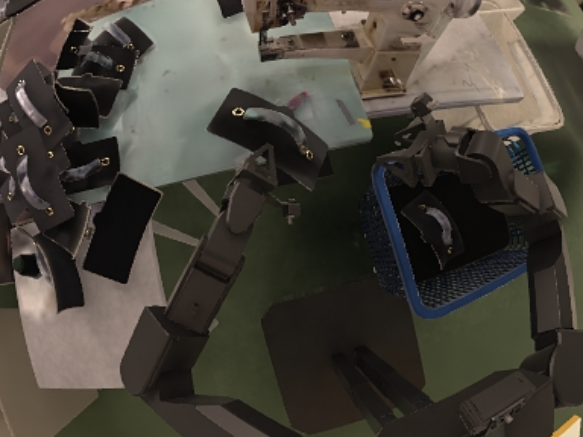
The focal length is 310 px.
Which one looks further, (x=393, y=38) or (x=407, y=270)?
(x=407, y=270)

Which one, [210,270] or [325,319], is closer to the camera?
[210,270]

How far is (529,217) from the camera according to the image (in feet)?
1.505

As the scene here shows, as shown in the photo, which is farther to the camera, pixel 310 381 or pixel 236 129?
pixel 310 381

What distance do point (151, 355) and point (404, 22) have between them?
2.659ft

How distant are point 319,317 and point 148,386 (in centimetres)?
83.3

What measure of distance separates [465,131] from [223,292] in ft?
1.500

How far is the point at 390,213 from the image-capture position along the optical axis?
0.736 m

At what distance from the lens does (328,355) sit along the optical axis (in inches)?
45.28

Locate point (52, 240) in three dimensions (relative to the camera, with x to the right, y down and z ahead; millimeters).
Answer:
(-621, 67, 640)

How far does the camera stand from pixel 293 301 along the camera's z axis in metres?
1.181

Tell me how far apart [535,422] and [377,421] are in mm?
376

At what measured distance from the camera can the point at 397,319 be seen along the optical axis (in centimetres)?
118.6

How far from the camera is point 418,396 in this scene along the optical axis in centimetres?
61.7

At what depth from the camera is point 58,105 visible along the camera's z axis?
0.588 metres

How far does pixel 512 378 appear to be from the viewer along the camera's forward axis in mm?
261

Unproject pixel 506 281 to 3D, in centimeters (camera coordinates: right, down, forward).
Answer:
(60.6, 18.9, 72.3)
